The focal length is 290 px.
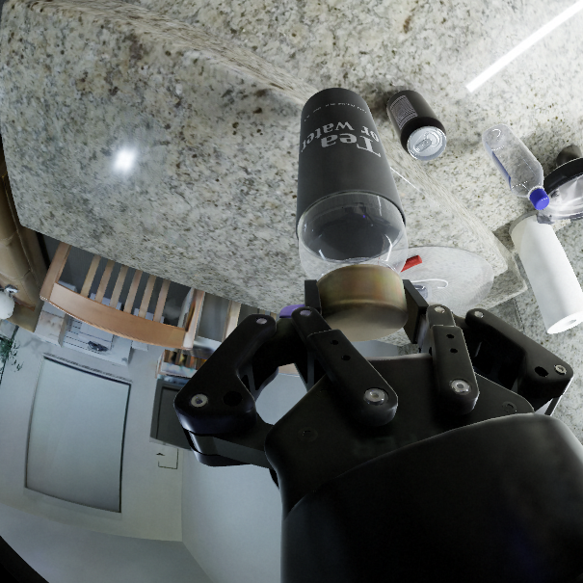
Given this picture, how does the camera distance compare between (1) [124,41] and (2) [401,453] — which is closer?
(2) [401,453]

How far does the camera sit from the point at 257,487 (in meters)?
1.558

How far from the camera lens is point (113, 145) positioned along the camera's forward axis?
33.5cm

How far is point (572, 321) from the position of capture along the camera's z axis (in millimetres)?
436

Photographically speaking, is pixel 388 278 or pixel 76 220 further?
pixel 76 220

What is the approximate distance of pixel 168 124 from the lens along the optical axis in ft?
1.032

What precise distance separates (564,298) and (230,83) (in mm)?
697

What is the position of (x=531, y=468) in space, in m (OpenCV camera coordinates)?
(0.033, 0.026, 0.027)

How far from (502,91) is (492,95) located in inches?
0.82

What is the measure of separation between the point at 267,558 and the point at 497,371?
6.359ft

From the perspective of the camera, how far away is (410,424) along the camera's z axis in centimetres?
6.9

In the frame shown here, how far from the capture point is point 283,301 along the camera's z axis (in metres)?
0.713

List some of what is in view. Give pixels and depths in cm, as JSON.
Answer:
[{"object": "paper towel roll", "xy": [561, 286], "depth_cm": 43.1}, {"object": "wooden chair", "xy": [124, 327], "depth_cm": 73.4}, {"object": "black can", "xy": [420, 119], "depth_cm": 29.9}, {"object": "bottle", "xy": [328, 232], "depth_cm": 14.9}]

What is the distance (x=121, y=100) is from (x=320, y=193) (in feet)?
1.045

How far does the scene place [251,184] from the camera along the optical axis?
0.406 metres

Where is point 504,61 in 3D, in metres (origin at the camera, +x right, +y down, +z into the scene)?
(0.319, -0.355, 0.265)

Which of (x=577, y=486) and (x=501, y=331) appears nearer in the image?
(x=577, y=486)

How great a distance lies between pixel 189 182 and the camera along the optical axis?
402 mm
